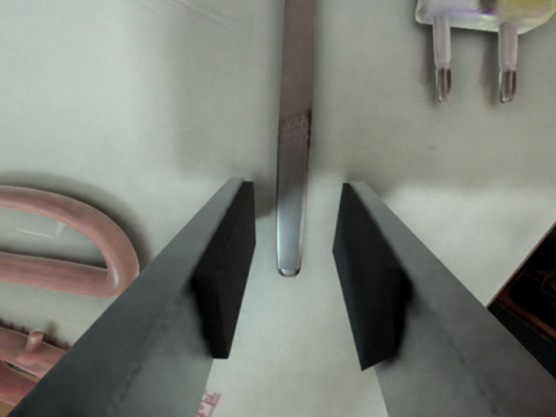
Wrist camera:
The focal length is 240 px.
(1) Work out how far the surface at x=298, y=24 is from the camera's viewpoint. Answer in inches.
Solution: 2.8 in.
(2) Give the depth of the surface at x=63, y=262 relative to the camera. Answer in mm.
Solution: 95 mm.
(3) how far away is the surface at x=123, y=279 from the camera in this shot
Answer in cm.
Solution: 8.7 cm.
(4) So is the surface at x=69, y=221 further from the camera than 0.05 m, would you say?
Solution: Yes.
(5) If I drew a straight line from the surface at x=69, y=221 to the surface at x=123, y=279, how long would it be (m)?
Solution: 0.026 m.
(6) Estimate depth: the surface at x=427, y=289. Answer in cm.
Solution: 3.1 cm.
